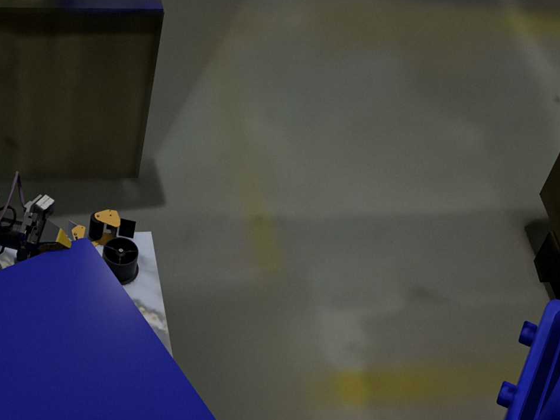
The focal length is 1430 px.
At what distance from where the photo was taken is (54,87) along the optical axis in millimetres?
3888

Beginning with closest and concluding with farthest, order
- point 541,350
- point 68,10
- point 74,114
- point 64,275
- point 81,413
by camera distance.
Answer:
1. point 81,413
2. point 64,275
3. point 541,350
4. point 68,10
5. point 74,114

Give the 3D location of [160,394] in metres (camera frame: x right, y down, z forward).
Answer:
(-0.221, 0.340, 2.633)

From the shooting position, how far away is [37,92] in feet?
12.776

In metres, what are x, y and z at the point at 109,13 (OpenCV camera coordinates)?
(-0.440, -0.507, 3.701)

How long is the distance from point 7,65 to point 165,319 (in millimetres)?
1113

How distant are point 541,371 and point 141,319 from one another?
1151mm

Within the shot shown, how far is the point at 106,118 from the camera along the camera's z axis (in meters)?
4.015

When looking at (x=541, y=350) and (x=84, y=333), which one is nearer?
(x=84, y=333)

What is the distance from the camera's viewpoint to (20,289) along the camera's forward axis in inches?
107.57

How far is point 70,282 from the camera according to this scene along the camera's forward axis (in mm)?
2760

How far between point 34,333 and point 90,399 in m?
0.177

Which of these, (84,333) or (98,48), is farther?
(98,48)

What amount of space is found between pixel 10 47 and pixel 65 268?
3.762 feet

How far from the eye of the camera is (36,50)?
3.773 meters

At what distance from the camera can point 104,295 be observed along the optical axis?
275.3 cm

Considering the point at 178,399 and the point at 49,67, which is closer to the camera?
the point at 178,399

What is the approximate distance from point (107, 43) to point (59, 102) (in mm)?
255

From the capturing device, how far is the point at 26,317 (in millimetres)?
2694

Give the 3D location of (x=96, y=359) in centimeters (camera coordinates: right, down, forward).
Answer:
(-34.3, 27.8, 265.9)

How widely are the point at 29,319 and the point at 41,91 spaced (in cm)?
132.3

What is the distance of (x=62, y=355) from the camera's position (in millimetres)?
2653

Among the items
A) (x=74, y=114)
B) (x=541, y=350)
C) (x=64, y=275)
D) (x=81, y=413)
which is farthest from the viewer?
(x=74, y=114)
